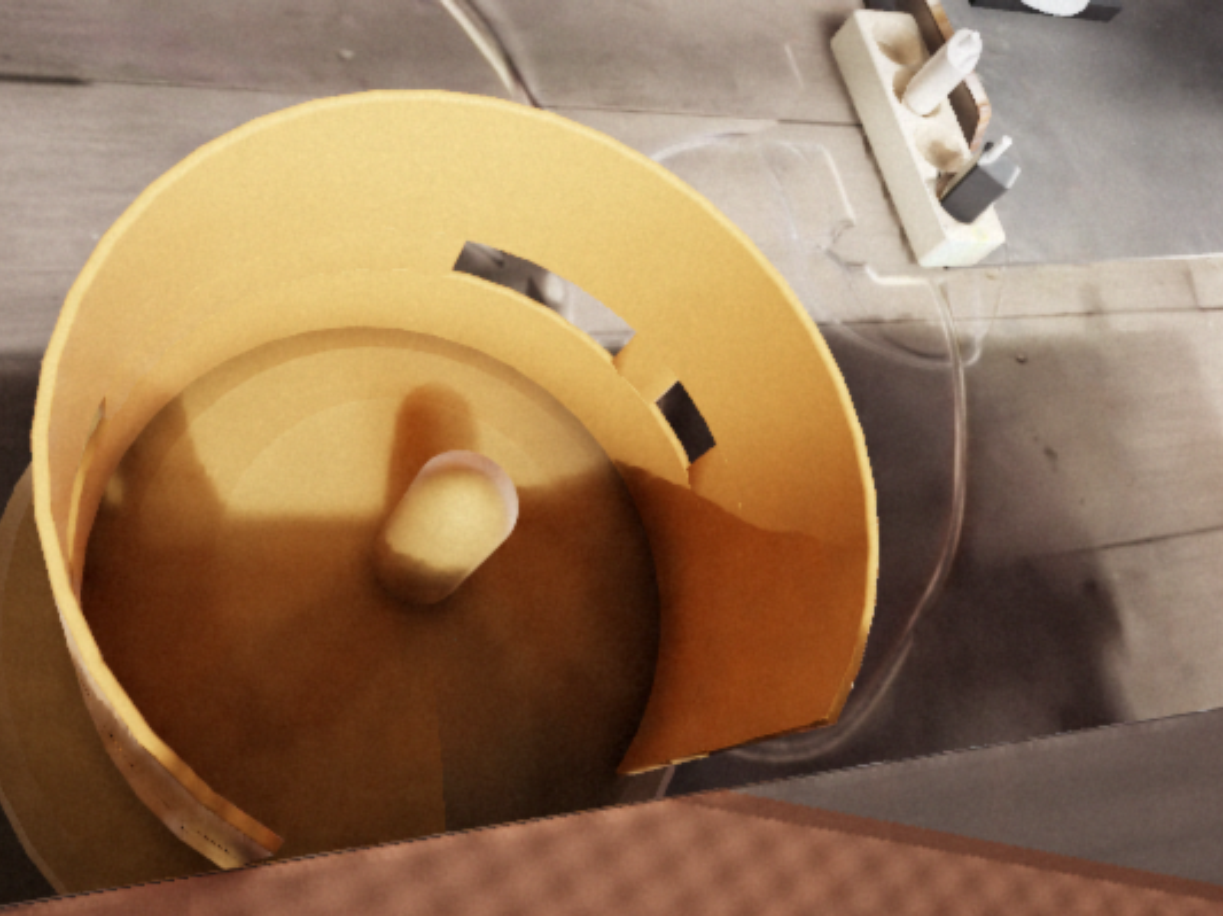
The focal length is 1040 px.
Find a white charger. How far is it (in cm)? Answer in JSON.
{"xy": [967, 44], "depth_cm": 72.2}
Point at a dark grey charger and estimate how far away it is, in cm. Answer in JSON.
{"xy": [1001, 168], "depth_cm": 70.5}
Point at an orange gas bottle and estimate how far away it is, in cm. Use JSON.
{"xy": [398, 609], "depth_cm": 30.4}
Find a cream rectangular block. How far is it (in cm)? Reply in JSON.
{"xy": [879, 37], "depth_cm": 80.3}
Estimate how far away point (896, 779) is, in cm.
27.6
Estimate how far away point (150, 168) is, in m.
0.575
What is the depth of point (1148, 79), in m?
0.955
